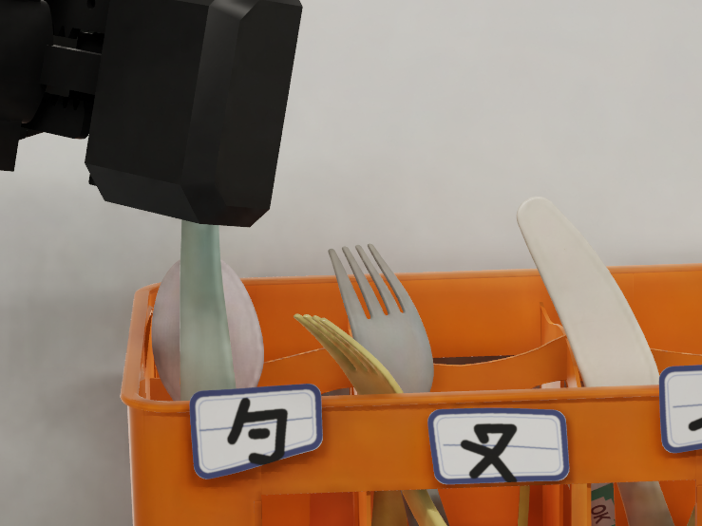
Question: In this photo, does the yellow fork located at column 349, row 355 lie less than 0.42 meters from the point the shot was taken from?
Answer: no

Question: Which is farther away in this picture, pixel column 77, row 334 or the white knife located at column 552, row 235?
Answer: pixel column 77, row 334

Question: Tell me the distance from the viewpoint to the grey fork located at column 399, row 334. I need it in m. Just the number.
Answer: 0.809

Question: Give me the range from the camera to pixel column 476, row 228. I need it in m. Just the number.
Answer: 0.914

